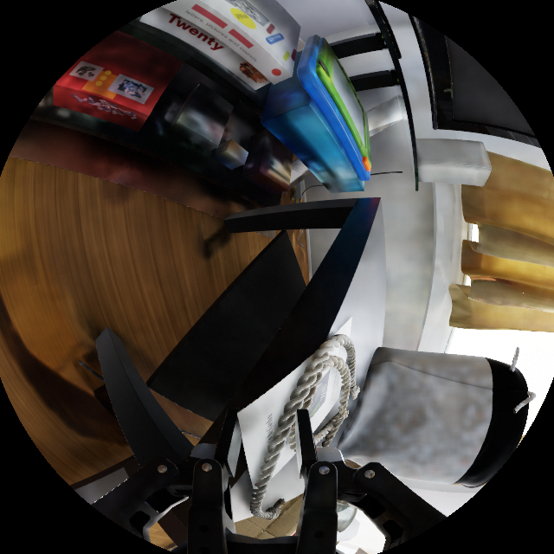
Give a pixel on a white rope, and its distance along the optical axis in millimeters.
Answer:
[350,348], 206 millimeters

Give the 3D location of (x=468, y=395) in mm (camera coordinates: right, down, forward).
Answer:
(431, 266, 252)

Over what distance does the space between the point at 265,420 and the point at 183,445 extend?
0.13m

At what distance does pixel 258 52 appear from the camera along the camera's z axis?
15.7 cm

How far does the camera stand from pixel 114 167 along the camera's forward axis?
0.32 metres

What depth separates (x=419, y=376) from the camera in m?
0.34

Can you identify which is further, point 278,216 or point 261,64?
point 278,216

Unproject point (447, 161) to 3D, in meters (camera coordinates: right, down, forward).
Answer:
(0.411, -0.279, 0.310)

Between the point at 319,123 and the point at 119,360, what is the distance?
51.2 centimetres

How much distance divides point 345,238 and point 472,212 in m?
0.59

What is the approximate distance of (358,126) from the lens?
0.34 meters

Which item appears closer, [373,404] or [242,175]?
[373,404]

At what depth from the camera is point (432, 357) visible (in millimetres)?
379

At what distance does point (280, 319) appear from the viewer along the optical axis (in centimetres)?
51.8

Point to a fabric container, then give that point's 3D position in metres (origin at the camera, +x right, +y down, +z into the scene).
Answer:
(446, 406), at (0.364, 0.278, 0.263)

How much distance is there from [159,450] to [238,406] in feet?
0.32

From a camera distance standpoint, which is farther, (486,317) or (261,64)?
(486,317)

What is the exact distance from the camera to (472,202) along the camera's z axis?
424mm

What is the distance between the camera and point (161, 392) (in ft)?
0.86
